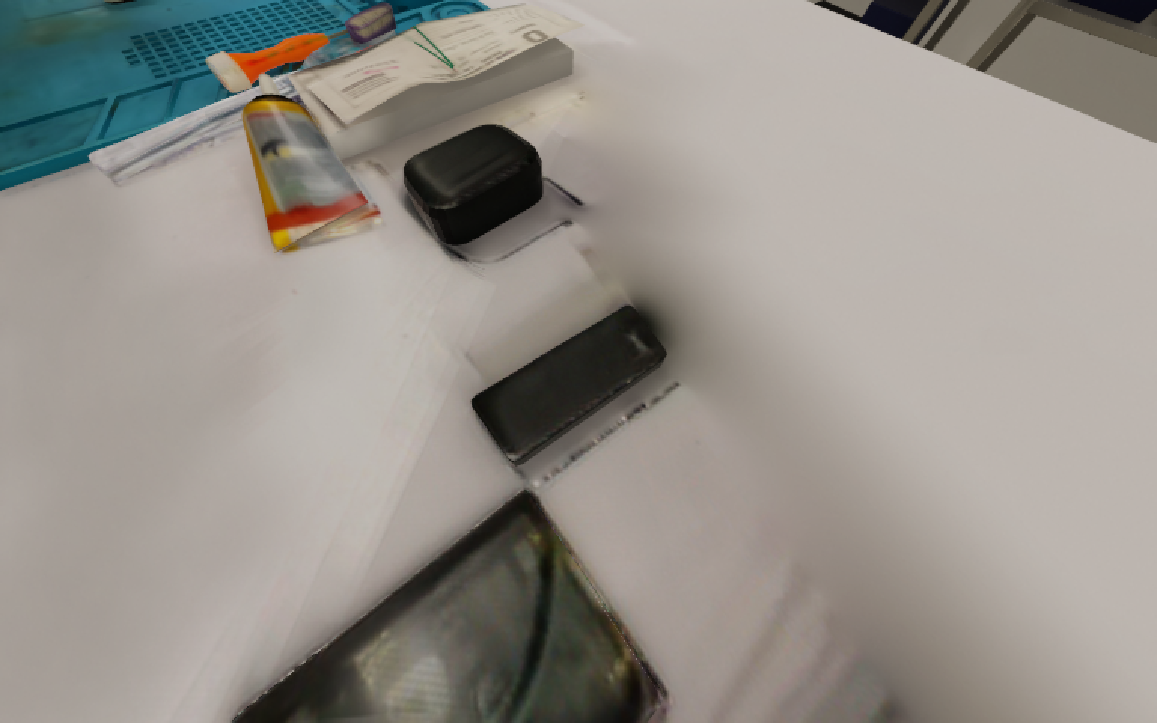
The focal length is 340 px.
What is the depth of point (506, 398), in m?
0.118
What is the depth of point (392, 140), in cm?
19.3
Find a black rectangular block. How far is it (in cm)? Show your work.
Pixel: (586, 365)
Opposite edges: (491, 435), (647, 325)
Span in pixels = sqrt((647 - 491)^2 + (435 - 325)^2) = 191 px
True span: about 7.0 cm
Distance from the camera = focal length * true span / span in pixels = 340 * 7.0 / 191 = 12.5 cm
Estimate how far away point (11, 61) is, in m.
0.207
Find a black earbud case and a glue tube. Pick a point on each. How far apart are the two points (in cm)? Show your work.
Black earbud case: pixel (473, 178), depth: about 15.0 cm
Glue tube: pixel (294, 179), depth: about 16.2 cm
Difference across the image: about 8.9 cm
Depth difference = 16.2 - 15.0 = 1.2 cm
Straight-line distance = sqrt(difference across the image^2 + depth difference^2) = sqrt(8.9^2 + 1.2^2) = 9.0 cm
